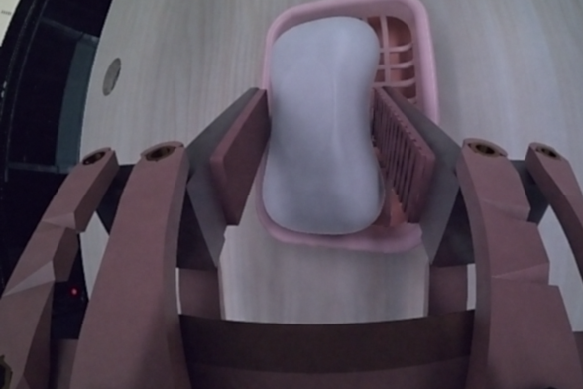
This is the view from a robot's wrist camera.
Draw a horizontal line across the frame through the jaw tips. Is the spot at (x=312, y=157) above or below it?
The spot at (x=312, y=157) appears below the jaw tips in the frame.
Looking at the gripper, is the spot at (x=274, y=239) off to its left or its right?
For the spot at (x=274, y=239), it's left.
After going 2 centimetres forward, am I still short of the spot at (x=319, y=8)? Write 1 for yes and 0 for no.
1
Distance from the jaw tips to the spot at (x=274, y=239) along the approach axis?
About 0.9 centimetres.
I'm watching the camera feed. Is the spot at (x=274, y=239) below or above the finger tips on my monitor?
In the shot, the spot at (x=274, y=239) is below the finger tips.
